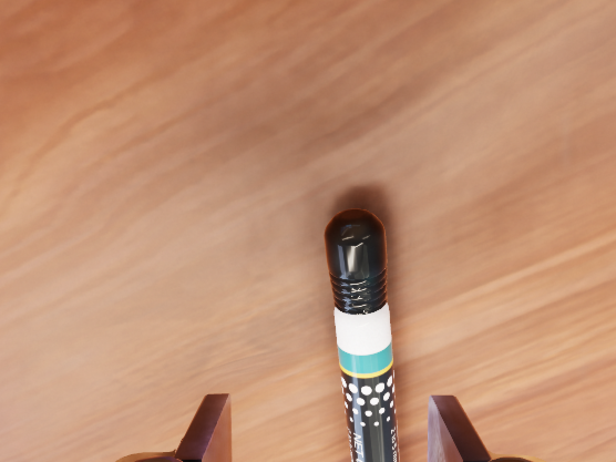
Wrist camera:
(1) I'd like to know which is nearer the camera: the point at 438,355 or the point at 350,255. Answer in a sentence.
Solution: The point at 350,255 is closer.
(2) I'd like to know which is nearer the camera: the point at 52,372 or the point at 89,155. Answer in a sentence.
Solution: The point at 89,155 is closer.
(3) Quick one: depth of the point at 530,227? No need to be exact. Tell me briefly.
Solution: Estimated at 19 cm.
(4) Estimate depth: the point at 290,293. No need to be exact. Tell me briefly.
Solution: Maybe 21 cm.
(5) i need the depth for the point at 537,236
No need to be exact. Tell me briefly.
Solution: Depth: 19 cm.
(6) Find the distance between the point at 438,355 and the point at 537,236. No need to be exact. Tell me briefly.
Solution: Somewhere around 5 cm.
